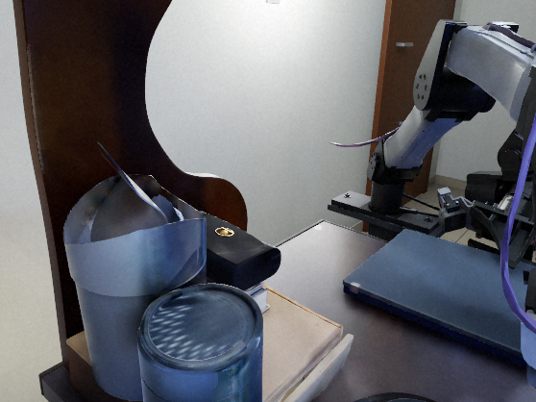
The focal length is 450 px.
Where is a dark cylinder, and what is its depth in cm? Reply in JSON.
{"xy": [185, 367], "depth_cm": 27.9}
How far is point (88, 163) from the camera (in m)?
0.444
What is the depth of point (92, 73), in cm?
42.9
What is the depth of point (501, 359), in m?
0.526
